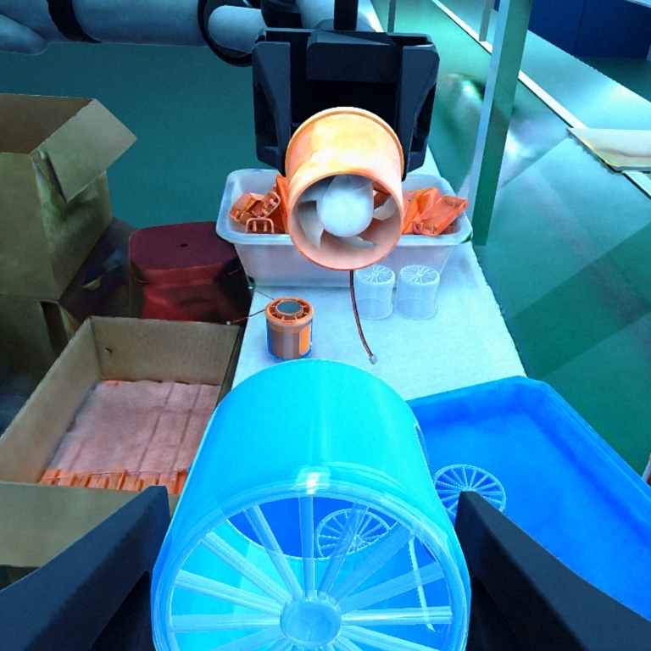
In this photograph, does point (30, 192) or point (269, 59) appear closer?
point (269, 59)

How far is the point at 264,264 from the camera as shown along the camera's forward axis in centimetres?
87.0

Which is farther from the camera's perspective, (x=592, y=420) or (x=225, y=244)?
(x=225, y=244)

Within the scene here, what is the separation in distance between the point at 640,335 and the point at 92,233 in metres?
1.412

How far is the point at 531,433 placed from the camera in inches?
22.35

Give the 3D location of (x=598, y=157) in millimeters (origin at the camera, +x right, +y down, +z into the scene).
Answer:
(629, -387, 1435)

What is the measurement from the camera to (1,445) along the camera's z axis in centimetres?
107.2

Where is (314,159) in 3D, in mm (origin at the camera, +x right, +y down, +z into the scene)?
(-5, -70, 262)

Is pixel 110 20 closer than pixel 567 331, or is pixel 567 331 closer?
pixel 110 20

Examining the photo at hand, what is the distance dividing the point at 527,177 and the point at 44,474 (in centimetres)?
115.8

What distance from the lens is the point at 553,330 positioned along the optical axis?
0.839m

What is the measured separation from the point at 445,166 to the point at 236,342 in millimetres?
598

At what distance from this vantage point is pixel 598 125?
1.671 metres

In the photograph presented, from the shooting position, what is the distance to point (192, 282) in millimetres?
1468

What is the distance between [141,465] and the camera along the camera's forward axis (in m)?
1.240

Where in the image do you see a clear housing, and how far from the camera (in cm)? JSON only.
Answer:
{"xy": [417, 297], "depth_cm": 81.7}

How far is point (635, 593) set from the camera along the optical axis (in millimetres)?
435

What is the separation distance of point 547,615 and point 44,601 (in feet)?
0.189
